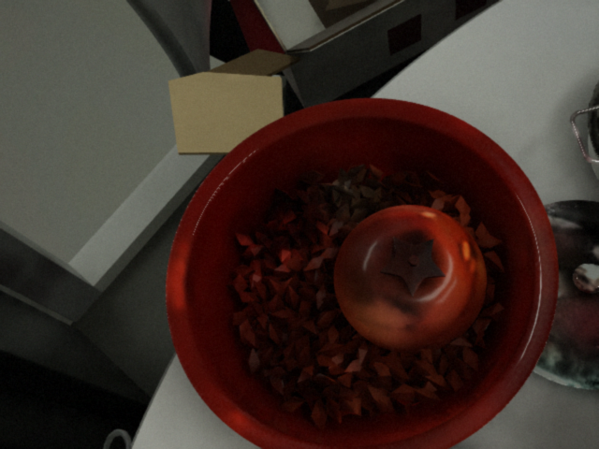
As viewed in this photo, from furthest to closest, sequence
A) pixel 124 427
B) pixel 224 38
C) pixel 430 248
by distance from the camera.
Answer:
1. pixel 124 427
2. pixel 224 38
3. pixel 430 248

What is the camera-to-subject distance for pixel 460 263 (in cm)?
25.6

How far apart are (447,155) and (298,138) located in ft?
0.230

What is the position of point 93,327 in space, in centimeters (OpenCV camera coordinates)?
(-37.6, 18.8, 116.8)

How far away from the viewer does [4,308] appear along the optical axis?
0.846 metres

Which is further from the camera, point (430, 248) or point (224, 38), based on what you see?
point (224, 38)

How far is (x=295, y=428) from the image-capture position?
0.855 ft

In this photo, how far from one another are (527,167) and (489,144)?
0.207 feet

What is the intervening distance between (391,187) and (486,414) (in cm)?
11.7

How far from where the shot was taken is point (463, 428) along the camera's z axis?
23.1cm

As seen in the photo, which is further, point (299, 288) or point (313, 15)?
point (313, 15)

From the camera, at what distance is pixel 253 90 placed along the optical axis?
450mm

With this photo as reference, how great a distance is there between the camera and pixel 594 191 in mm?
314

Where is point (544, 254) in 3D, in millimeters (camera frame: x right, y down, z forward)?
(96, 12, 251)

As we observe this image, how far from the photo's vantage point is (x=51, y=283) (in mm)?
1061

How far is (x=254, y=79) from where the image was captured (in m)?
0.454

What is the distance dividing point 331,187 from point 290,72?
332 mm
